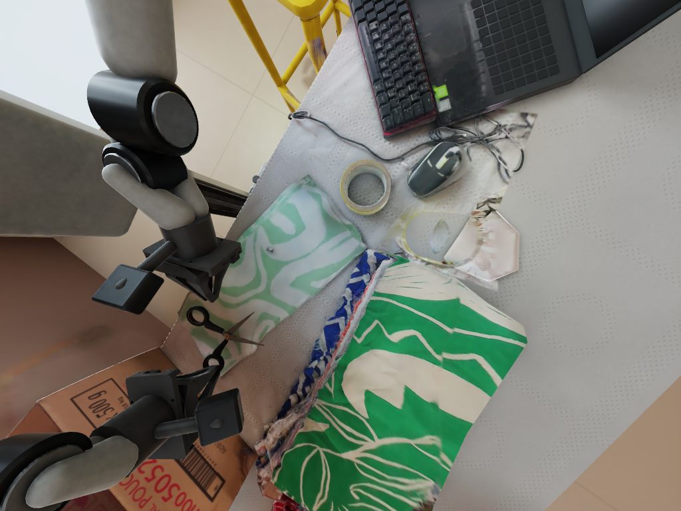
The nearer to the camera, of the black computer mouse at (445, 164) and the surface at (315, 67), is the black computer mouse at (445, 164).
The distance from the camera to the black cable at (447, 139) is 17.5 inches.
The 3D distance between the surface at (317, 52) and the black handled scissors at (222, 345) comes to 25.9 inches.
Subtracting the depth of the black handled scissors at (222, 345) from that of the black keyboard at (391, 70) gives 3.4 inches.
The estimated depth of the yellow tape roll at (356, 168) from the camera is 17.5 inches.
The camera sees the yellow stool at (309, 23) at a depth of 18.4 inches.
